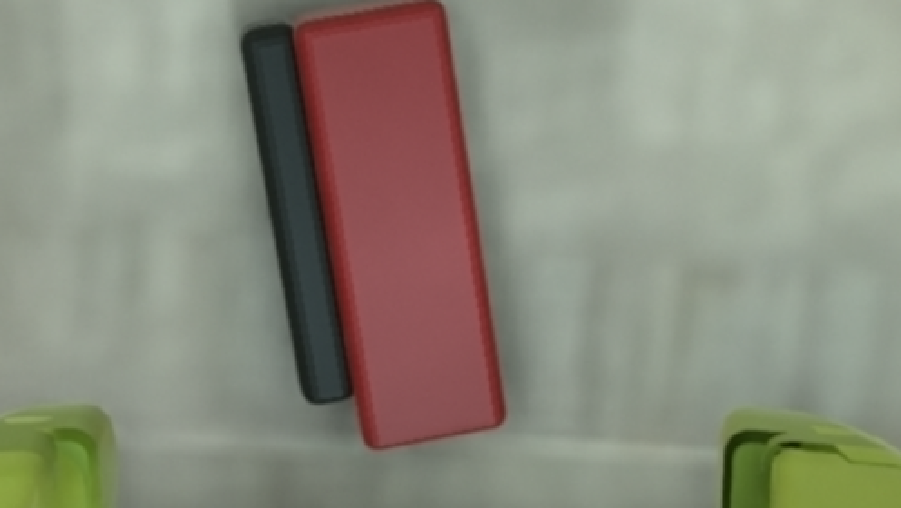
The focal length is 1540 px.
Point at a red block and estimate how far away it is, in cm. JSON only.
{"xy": [339, 91], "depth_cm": 11.2}
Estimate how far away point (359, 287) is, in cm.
11.5
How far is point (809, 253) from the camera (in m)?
0.124
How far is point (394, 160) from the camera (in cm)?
11.4
